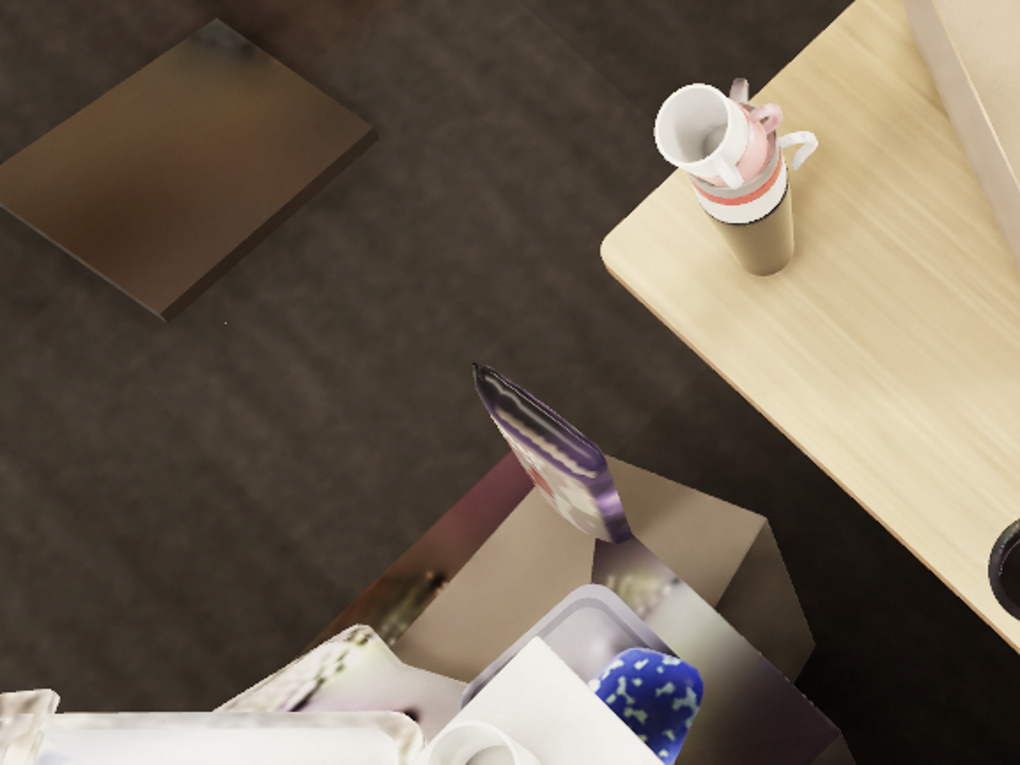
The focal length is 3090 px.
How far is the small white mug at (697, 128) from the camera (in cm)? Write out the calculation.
Physical size ≈ 6.8 cm
Endpoints: (658, 114), (745, 145)
Size in the image = √((745 − 658)² + (145 − 114)²) = 92 px
Distance from the camera = focal length × physical size / size in the image = 3090 × 6.8 / 92 = 228.4 cm
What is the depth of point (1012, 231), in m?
2.374
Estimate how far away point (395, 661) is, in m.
2.777
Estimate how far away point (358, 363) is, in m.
3.420
